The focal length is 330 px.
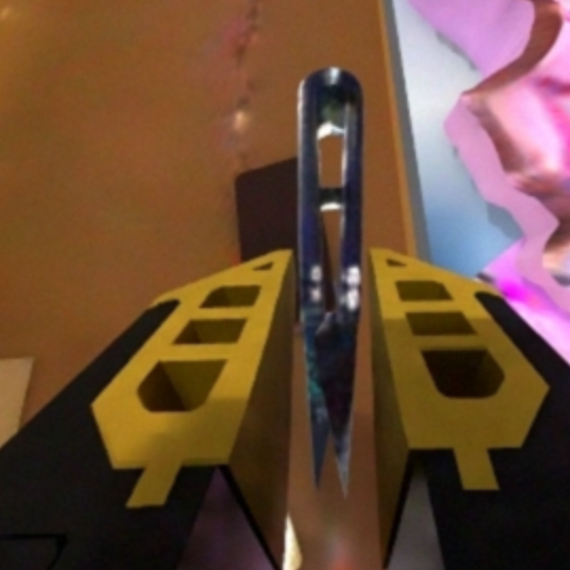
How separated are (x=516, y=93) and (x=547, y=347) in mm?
173

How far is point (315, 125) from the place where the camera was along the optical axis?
0.295ft

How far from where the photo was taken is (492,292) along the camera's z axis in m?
0.065

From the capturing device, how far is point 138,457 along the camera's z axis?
0.047 meters

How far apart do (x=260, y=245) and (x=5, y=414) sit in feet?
0.754

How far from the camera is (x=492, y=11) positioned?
0.444ft

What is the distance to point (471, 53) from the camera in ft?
0.572

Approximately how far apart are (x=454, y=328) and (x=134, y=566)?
0.180 ft

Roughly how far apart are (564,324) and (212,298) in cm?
19.9

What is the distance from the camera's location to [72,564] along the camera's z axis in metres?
0.039

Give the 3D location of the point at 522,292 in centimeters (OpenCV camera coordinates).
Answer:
(14.1, -0.1, 17.8)

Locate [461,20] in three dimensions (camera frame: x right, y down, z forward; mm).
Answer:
(120, -180, 158)

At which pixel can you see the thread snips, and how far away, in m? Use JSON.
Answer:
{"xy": [332, 366], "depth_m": 0.088}

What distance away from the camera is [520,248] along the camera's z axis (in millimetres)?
177

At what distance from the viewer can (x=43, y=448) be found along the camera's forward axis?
0.050 metres
